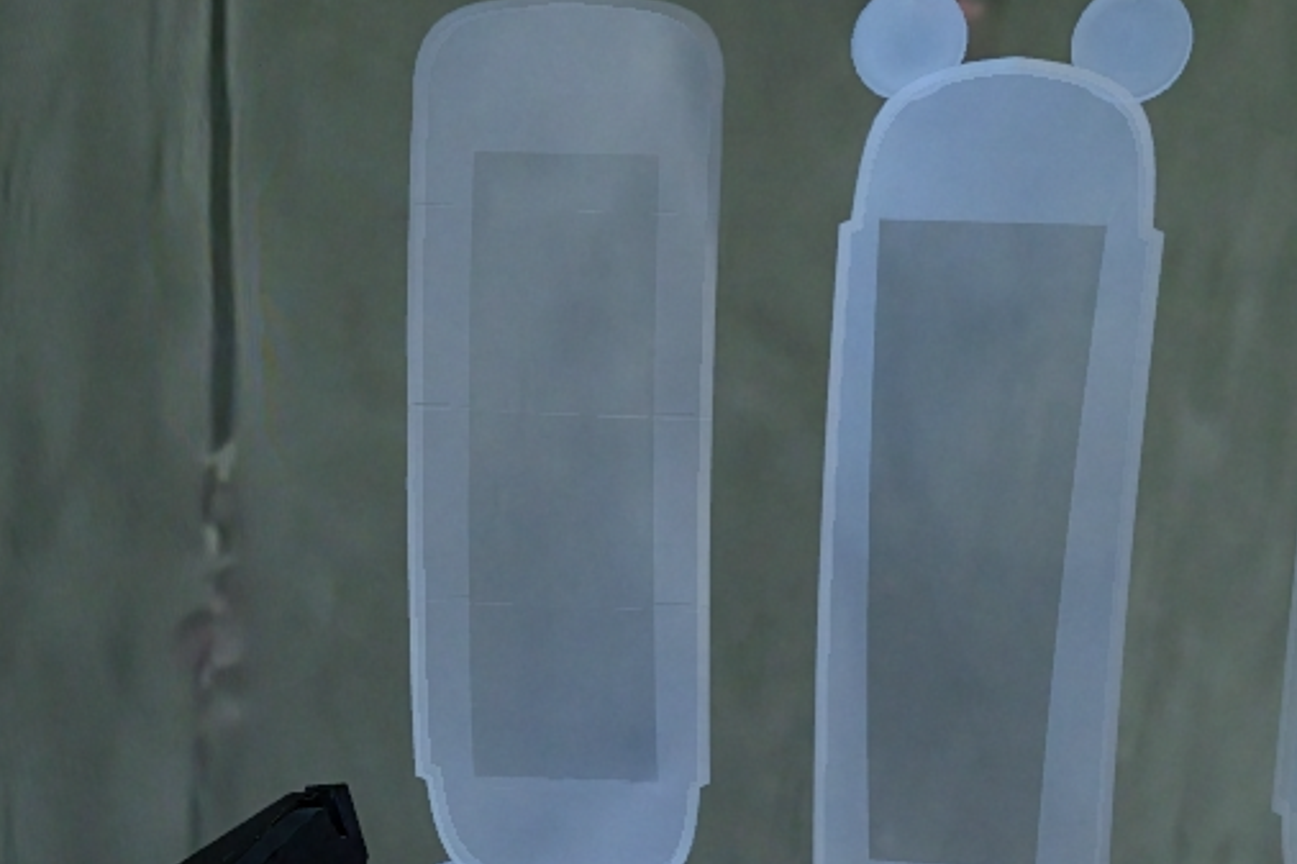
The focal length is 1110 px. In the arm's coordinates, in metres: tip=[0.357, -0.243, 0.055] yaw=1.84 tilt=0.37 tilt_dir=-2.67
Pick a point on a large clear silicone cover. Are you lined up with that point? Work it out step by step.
Large clear silicone cover: at (562, 193)
Going straight down, the gripper lands at: (875, 511)
Offset right in the picture: about -0.059 m
Offset up in the picture: about 0.071 m
Picture right, in the arm's axes = (cos(yaw), sin(yaw)) = (cos(1.84), sin(1.84)) = (-0.266, 0.964)
Picture up, in the arm's axes = (-sin(yaw), cos(yaw)) = (-0.964, -0.266)
Move = offset right * picture right + offset up * picture up = -0.059 * (-0.266, 0.964) + 0.071 * (-0.964, -0.266) = (-0.053, -0.076) m
Goal = tip + move = (0.357, -0.243) + (-0.053, -0.076) = (0.304, -0.319) m
Length of the move = sqrt((-0.053)^2 + (-0.076)^2) = 0.093 m
Lined up (within 0.02 m)? 0.093 >= 0.02, so no
